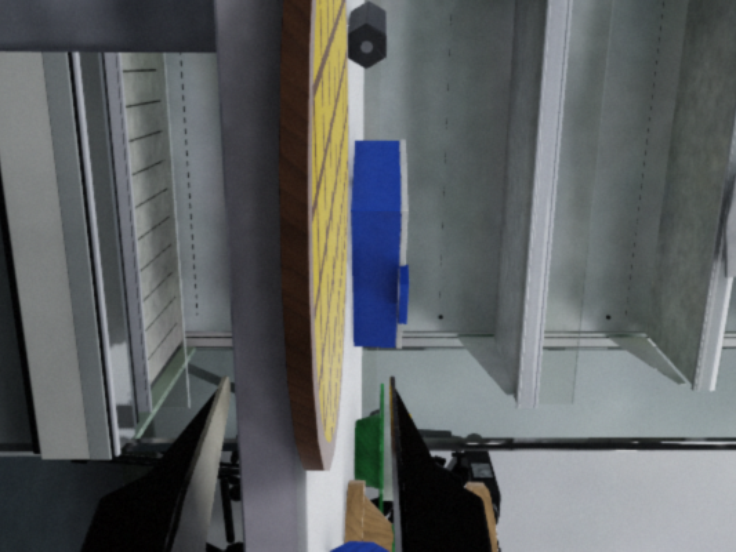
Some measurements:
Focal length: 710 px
sensor-to-box seen at (372, 307) distance: 480mm.
the black hexagonal cylinder seen at (373, 35) depth: 348mm.
more distant: the round yellow disc seen at (315, 402) or point (21, 541): Point (21, 541).
3D dist the box seen at (372, 307) to point (710, 178): 1069mm.
point (657, 64) depth value: 1479mm.
closer to viewer point (24, 464) vs point (89, 454): Point (89, 454).
point (37, 57) depth estimate: 980mm.
